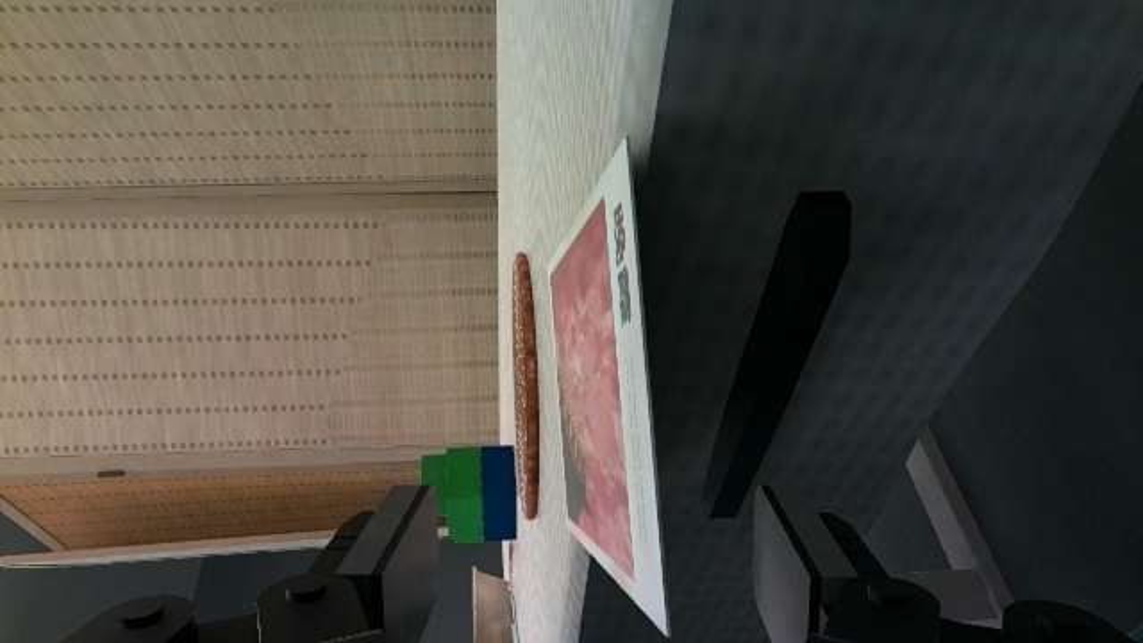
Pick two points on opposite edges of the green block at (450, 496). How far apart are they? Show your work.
Real size: about 8.1 cm
Opposite edges: (450, 448), (450, 537)
Size in the image = 537 - 448 = 89 px
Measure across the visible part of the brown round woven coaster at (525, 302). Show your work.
Real size: about 14.9 cm
Opposite edges: (520, 252), (531, 519)
Size in the image = sqrt((531 - 520)^2 + (519 - 252)^2) = 267 px
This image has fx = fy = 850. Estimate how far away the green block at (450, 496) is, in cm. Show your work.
Distance from the camera = focal length * real size / size in the image = 850 * 8.1 / 89 = 77.4 cm
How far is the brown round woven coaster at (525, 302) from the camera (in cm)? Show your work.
Distance from the camera = focal length * real size / size in the image = 850 * 14.9 / 267 = 47.4 cm
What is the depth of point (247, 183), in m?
1.45
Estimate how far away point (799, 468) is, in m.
0.27
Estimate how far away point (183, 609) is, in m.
0.10
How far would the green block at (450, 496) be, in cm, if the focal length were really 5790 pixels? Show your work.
Distance from the camera = focal length * real size / size in the image = 5790 * 8.1 / 89 = 527.0 cm
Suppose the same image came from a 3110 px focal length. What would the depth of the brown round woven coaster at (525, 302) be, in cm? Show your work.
Distance from the camera = focal length * real size / size in the image = 3110 * 14.9 / 267 = 173.6 cm
